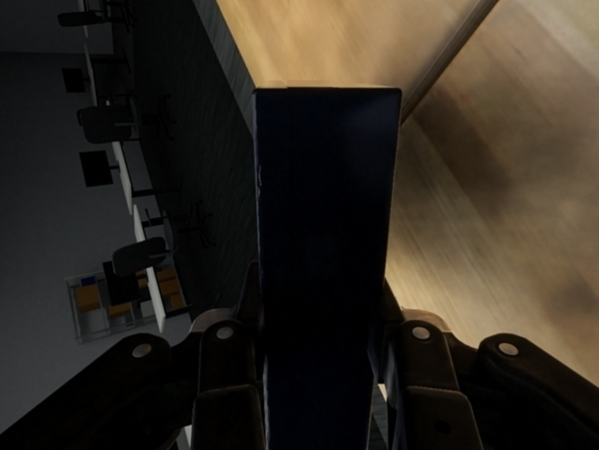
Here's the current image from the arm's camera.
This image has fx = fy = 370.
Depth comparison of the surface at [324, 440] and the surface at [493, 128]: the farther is the surface at [493, 128].
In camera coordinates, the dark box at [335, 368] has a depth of 122 mm.
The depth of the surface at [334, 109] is 92 mm.
